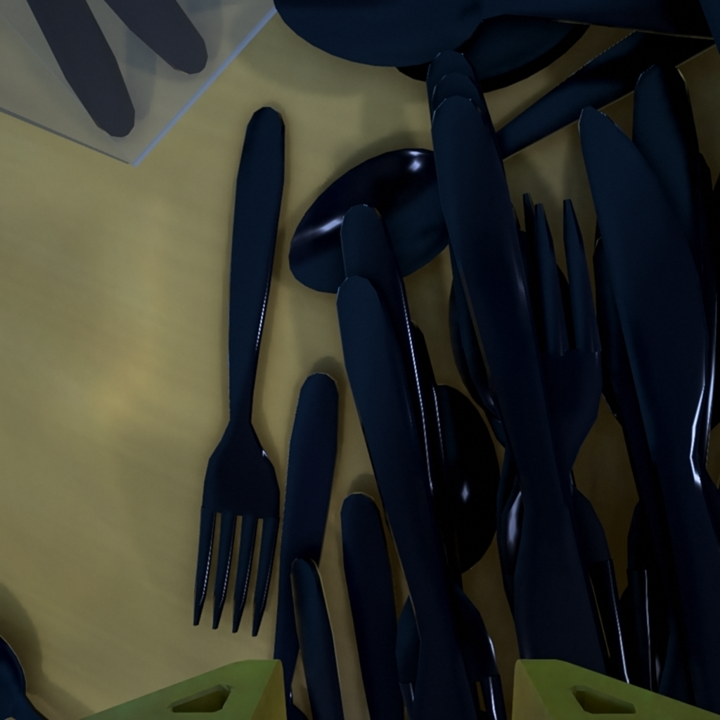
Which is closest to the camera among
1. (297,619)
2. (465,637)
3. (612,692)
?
(612,692)

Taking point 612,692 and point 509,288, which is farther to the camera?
point 509,288

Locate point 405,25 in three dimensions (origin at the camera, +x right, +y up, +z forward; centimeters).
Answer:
(1.1, 7.9, 17.9)

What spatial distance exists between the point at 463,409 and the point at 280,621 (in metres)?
0.08

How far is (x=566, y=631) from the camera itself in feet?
0.52

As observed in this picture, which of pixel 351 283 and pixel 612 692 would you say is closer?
pixel 612 692

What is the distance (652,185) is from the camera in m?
0.16

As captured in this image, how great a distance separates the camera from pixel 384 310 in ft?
0.57

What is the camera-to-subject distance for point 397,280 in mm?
176

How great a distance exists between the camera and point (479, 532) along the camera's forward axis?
7.48 inches

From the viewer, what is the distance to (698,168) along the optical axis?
163 mm

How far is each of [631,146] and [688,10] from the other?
0.03m

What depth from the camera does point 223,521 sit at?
21.1 cm

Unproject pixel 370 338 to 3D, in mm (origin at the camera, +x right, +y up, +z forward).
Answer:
(2, 5, 175)

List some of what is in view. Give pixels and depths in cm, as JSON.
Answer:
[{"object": "dark blue utensil", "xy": [305, 570], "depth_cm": 19.7}, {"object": "dark blue knife", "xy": [553, 616], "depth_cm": 15.9}, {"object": "dark blue fork", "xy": [252, 497], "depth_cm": 20.9}]

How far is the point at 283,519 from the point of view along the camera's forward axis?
0.21 m

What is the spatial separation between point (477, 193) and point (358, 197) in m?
0.05

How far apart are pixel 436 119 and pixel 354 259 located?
1.52 inches
